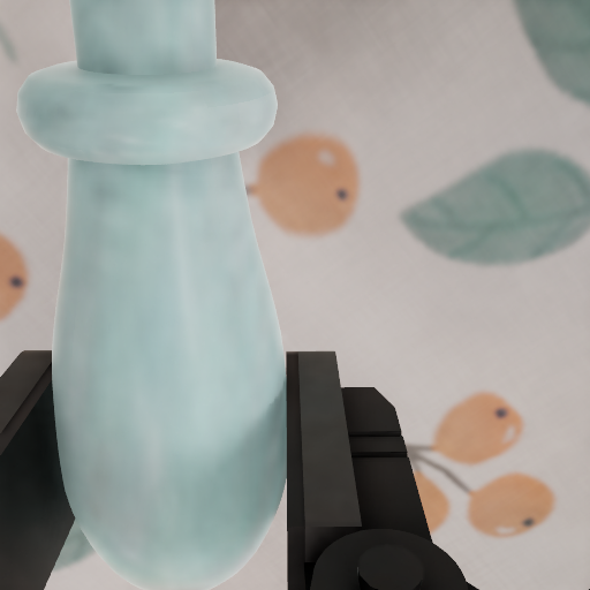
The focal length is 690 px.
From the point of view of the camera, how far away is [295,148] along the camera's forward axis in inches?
5.81

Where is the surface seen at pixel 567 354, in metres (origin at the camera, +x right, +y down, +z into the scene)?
(0.067, 0.015, 0.168)

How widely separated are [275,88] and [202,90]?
85mm

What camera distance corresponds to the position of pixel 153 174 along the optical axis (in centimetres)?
6.6

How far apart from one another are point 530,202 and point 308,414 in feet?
0.321

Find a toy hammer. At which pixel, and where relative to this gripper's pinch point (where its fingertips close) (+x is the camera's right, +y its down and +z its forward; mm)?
(140,363), offset (-1, -12, -22)

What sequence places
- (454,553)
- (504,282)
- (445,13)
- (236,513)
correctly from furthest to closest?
(454,553), (504,282), (445,13), (236,513)

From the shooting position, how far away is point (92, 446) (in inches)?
2.98

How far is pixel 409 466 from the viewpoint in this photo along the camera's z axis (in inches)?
2.95

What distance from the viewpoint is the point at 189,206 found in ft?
0.223

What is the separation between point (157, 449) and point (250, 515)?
16 mm

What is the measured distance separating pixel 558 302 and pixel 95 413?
0.404 feet

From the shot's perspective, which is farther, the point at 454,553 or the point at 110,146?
the point at 454,553

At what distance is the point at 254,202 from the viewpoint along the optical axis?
0.152 meters

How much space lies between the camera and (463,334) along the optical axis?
0.544 feet

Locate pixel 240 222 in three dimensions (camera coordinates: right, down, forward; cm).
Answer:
(-0.6, -0.8, 7.3)

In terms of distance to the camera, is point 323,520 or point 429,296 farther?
point 429,296

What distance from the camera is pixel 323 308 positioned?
16.2cm
